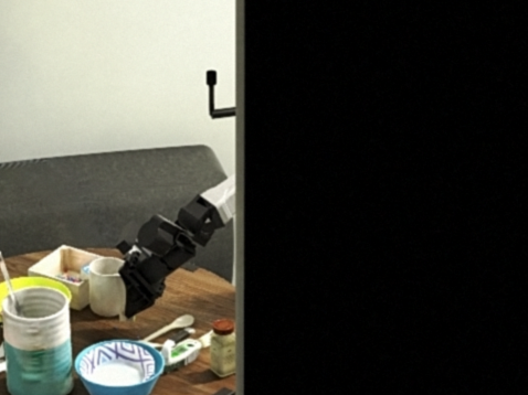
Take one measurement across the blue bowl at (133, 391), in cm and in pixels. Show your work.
Real size ≈ 16.5 cm
Edge pixels: (76, 372), (160, 372)
Apparent size = 160 - 76 = 84 px
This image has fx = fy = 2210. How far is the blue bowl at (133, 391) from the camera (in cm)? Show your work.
Depth = focal length × real size / apparent size = 2210 × 16.5 / 84 = 434.1 cm
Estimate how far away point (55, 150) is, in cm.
594.3
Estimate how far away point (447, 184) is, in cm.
263.8
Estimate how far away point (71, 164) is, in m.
5.904
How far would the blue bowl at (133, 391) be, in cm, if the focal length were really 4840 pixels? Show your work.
Depth = focal length × real size / apparent size = 4840 × 16.5 / 84 = 950.7 cm
